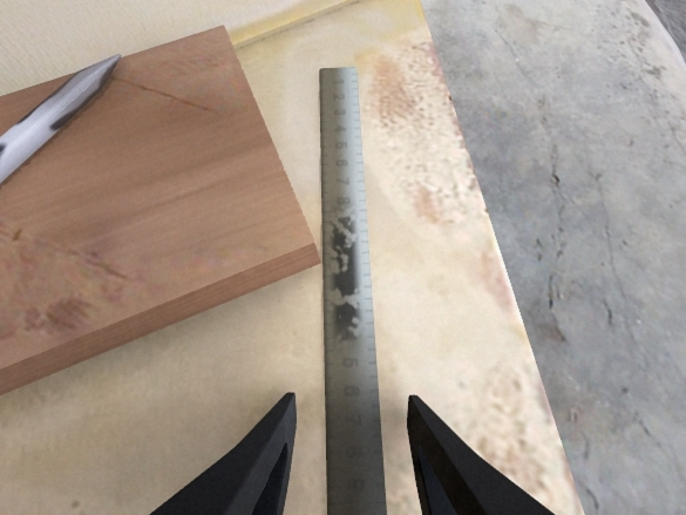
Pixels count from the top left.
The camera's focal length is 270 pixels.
<question>How do the grey metal ruler located at (346, 204) and the surface at (175, 228) compare, which is closer to the camera?</question>
<answer>the surface at (175, 228)</answer>
<question>Is the brown wooden block located at (137, 210) less than 20 cm out from the lens? Answer yes or no.</question>
<answer>yes</answer>
<question>Give the depth of the surface at (97, 269) relative to the camera.</question>
<answer>about 8.4 cm</answer>
<question>Which of the surface at (199, 237) and the surface at (201, 46) is the camera farther from?</question>
<answer>the surface at (201, 46)</answer>
<question>the depth at the surface at (51, 204)?</question>
<answer>about 9.0 cm</answer>
<question>For this image, determine the depth of the surface at (216, 168).</question>
<answer>about 9.4 cm</answer>
<question>How far does the camera sit from the surface at (113, 136)?</question>
<answer>about 9.7 cm</answer>
